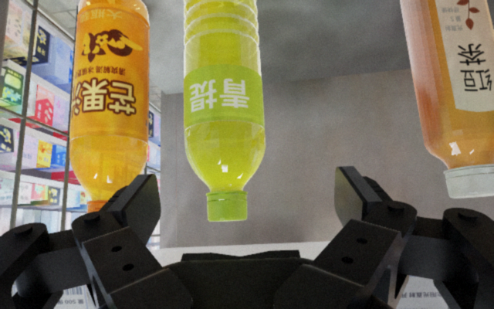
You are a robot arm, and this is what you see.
Which way is the lime green bottle @ x=239, y=110 from the hand, and how far along each of the hand's axes? Answer in a sentence.
I'd say 0.006 m to the left, 0.016 m up and 0.098 m forward.
Which way is the surface at x=88, y=48 from the hand, and how far along each of the hand's axes? Answer in a sentence.
I'd say 0.131 m to the left, 0.058 m up and 0.144 m forward.
Which way is the surface at x=228, y=194 from the hand, and how far along each of the hand's axes? Answer in a sentence.
I'd say 0.014 m to the left, 0.042 m down and 0.080 m forward.
Should the hand be moved left or right to match up with the surface at x=287, y=172? Answer in a sentence.
The answer is right.
